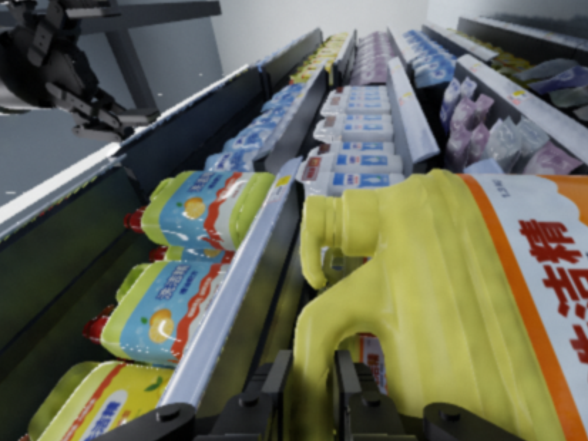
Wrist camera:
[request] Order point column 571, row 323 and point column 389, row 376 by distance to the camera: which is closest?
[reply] point column 571, row 323
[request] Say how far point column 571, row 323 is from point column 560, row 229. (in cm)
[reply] roughly 3.8 cm
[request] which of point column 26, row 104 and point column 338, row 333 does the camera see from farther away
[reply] point column 26, row 104
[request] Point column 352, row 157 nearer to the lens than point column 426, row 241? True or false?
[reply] false
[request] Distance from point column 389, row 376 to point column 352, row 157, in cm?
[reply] roughly 54.1 cm
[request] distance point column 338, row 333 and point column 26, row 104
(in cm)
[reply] roughly 39.9 cm
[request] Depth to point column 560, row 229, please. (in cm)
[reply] roughly 10.1 cm
